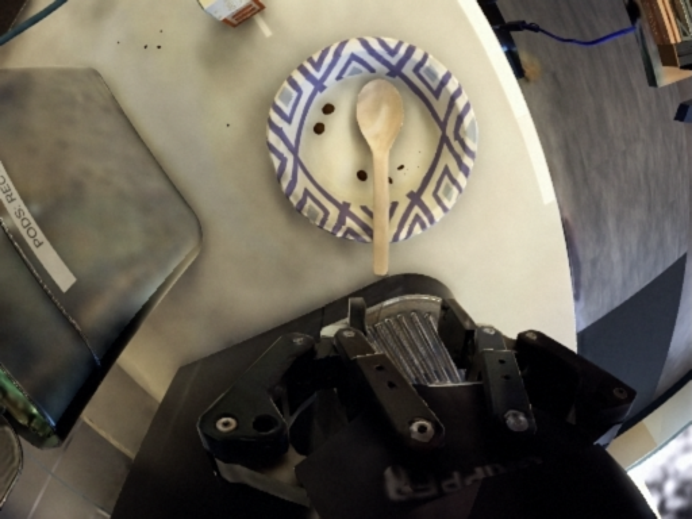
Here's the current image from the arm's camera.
Weighing the point at 46,258 against the blue patterned paper bowl at 315,193 for camera distance, the nearer is the point at 46,258.
The range from the camera to the spoon at 381,95 is 216 mm.
Measured from the camera, the point at 437,81 is 186 mm away.
Seen from the camera, the point at 545,287 lies at a depth of 298 mm.
Ranking the point at 529,170 and the point at 629,226 by depth, the farther comes out as the point at 629,226.
The distance between the lens and the point at 212,104 is 221 mm.
